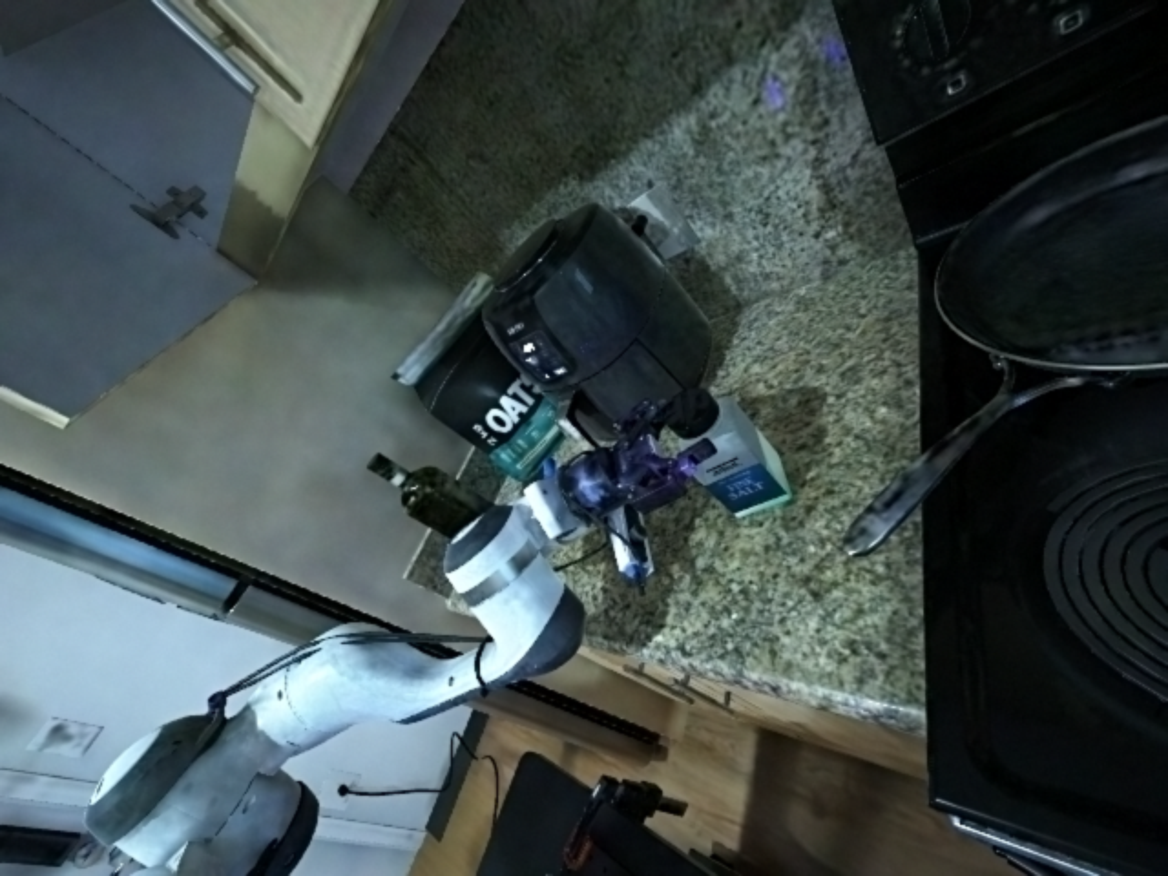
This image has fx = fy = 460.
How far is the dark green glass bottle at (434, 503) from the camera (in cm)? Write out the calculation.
Actual size ~ 8.8 cm
Endpoints: (422, 523), (452, 477)
Size in pixels = sqrt((452 - 422)**2 + (523 - 477)**2) = 55 px
Depth = focal length * actual size / size in pixels = 460 * 8.8 / 55 = 73.6 cm
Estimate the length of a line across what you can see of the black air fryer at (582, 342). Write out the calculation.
Actual size ~ 27.7 cm
Endpoints: (537, 388), (662, 263)
Size in pixels = sqrt((662 - 537)**2 + (388 - 263)**2) = 177 px
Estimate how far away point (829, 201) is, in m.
0.635
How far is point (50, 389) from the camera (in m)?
0.458
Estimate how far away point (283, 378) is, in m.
0.798
